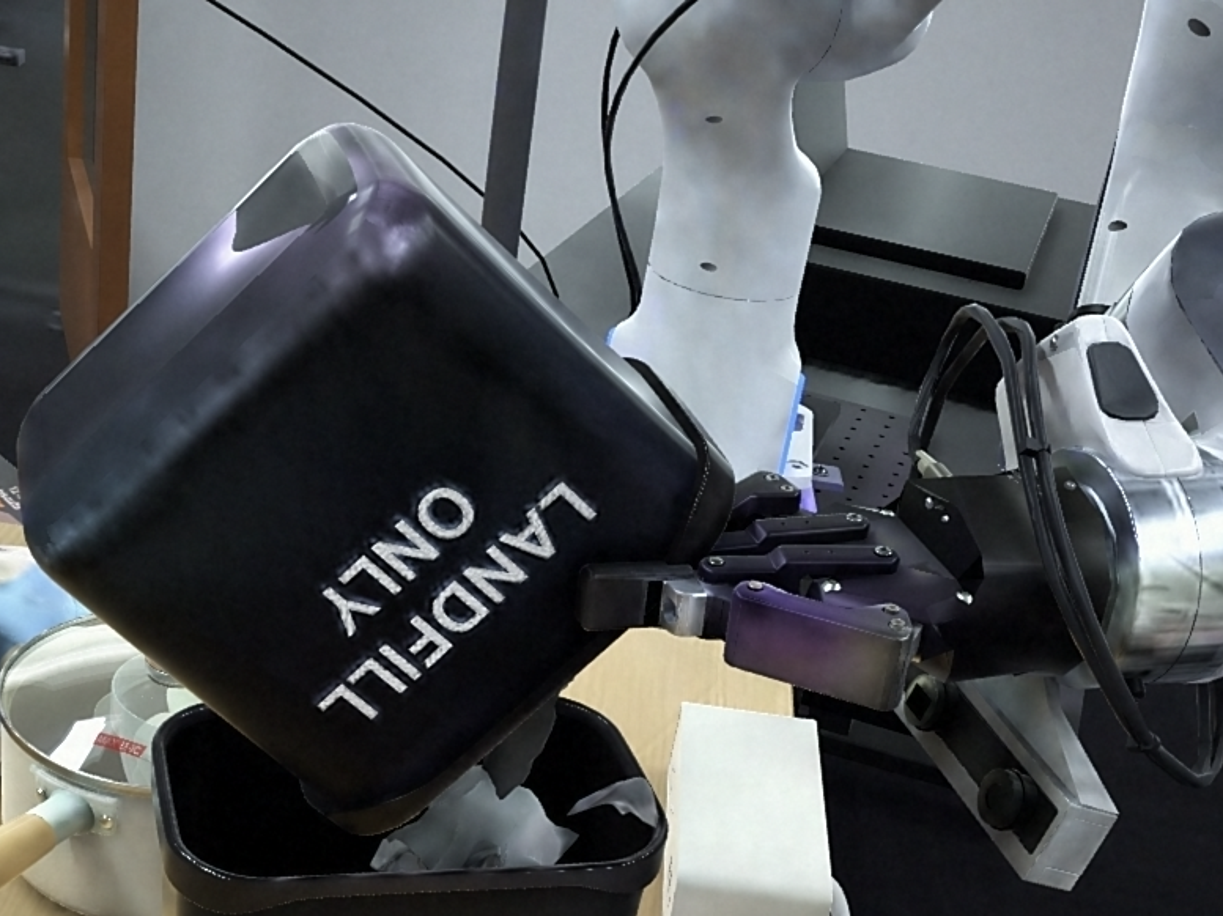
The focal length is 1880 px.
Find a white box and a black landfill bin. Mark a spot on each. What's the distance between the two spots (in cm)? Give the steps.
White box: at (754, 779), depth ≈ 96.7 cm
Black landfill bin: at (416, 400), depth ≈ 57.5 cm
Difference in the image plane ≈ 21.1 cm
Depth difference = 96.7 - 57.5 = 39.2 cm
Total distance = sqrt(difference in the image plane^2 + depth difference^2) = sqrt(21.1^2 + 39.2^2) = 44.5 cm
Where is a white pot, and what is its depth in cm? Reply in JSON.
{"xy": [107, 849], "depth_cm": 85.6}
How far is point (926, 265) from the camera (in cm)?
176.8
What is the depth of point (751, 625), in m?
0.60
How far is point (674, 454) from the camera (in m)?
0.62
